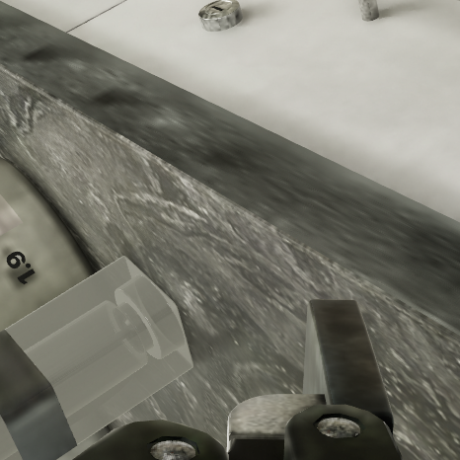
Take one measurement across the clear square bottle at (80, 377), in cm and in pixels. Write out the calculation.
True size ≈ 6.3 cm
Edges: (37, 308), (108, 423)
Size in pixels = sqrt((108 - 37)^2 + (423 - 308)^2) = 135 px
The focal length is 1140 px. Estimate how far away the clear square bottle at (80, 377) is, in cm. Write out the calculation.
Distance from the camera = focal length * true size / size in pixels = 1140 * 6.3 / 135 = 53.2 cm
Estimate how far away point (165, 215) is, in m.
0.471
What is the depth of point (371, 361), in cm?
14.7
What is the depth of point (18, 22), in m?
0.604
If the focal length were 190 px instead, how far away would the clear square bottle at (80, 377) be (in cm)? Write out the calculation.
Distance from the camera = focal length * true size / size in pixels = 190 * 6.3 / 135 = 8.9 cm
